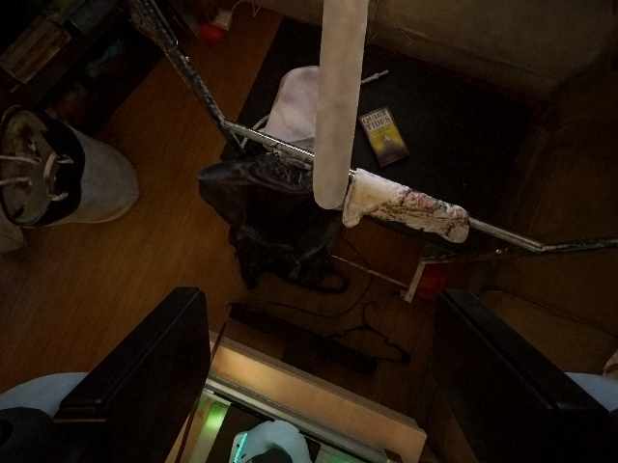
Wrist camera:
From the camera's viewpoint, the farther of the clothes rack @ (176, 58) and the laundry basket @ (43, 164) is the laundry basket.
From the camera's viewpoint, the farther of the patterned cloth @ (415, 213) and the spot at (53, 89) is the spot at (53, 89).
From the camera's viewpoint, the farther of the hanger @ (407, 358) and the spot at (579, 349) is the hanger @ (407, 358).
